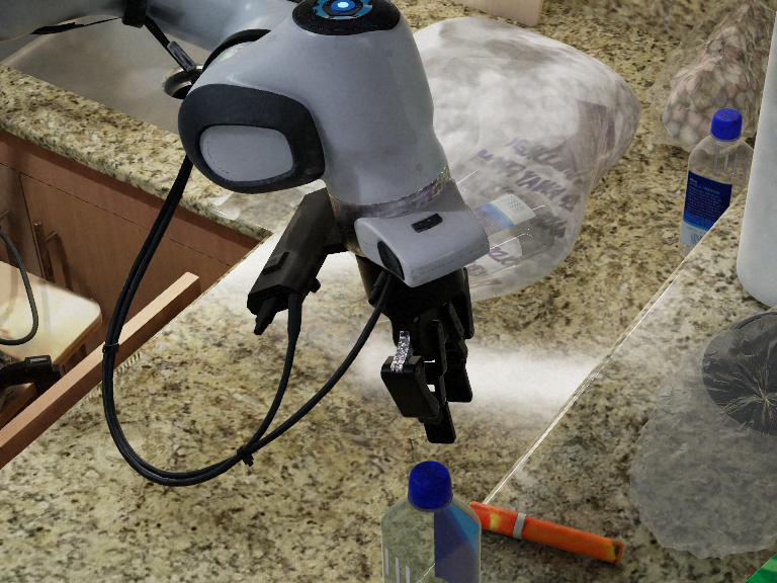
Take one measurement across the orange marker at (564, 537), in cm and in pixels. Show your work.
Actual size ≈ 8.8 cm
Edges: (515, 524), (621, 552)
Size in pixels = √((621 - 515)² + (552 - 524)²) = 110 px
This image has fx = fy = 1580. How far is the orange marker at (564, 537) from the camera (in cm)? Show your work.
Depth = focal length × actual size / size in pixels = 1580 × 8.8 / 110 = 126.4 cm
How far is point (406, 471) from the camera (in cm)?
150.3
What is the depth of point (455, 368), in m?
1.240
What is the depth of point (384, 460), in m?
1.515
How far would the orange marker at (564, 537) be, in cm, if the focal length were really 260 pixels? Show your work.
Depth = focal length × actual size / size in pixels = 260 × 8.8 / 110 = 20.8 cm
